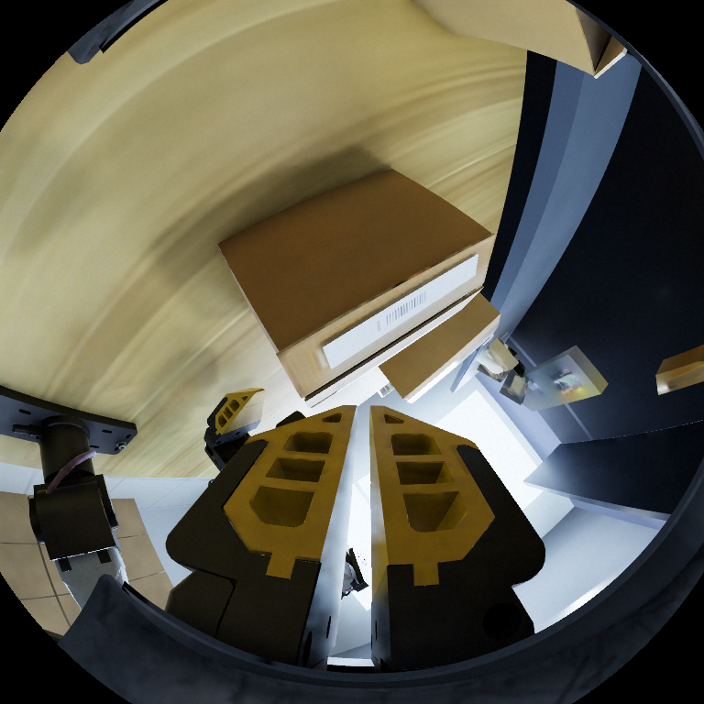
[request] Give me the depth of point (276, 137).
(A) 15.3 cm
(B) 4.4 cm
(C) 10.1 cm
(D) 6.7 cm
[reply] A
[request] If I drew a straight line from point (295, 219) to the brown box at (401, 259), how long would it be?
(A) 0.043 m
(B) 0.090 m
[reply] B
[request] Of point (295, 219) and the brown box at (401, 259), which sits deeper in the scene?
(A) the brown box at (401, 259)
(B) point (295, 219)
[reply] B
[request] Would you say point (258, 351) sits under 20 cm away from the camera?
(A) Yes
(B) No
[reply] B
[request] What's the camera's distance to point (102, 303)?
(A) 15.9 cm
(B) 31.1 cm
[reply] A
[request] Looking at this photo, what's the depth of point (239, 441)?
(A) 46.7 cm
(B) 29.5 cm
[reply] B
